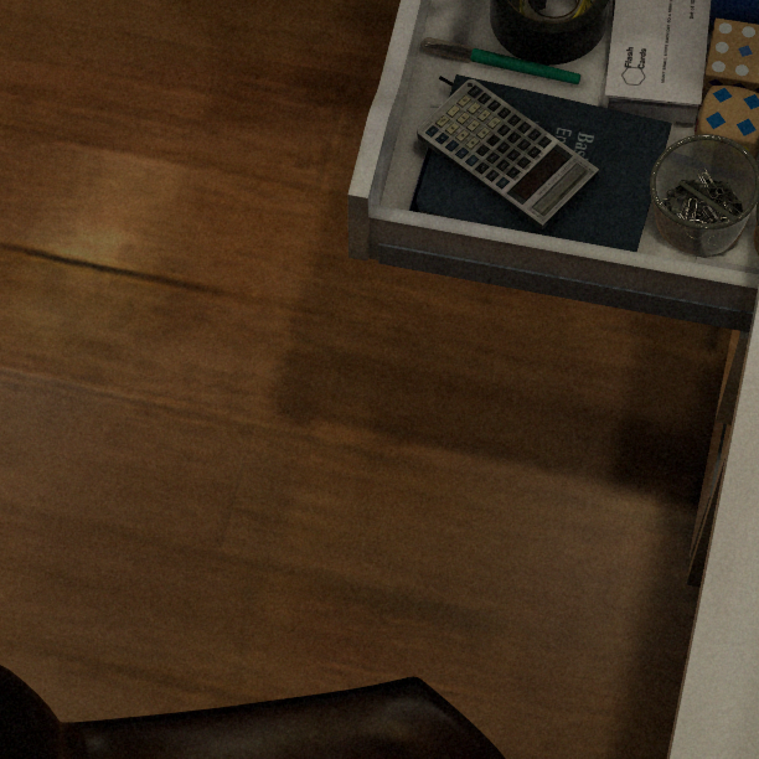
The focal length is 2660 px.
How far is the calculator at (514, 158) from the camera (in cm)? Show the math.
Real size ≈ 13.4 cm
Edges: (441, 104), (571, 200)
Size in the image = √((571 − 441)² + (200 − 104)²) = 162 px
Distance = focal length × real size ÷ size in the image = 2660 × 13.4 ÷ 162 = 220.0 cm
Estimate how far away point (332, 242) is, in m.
2.713
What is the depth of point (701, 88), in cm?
214.2
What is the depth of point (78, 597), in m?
2.560
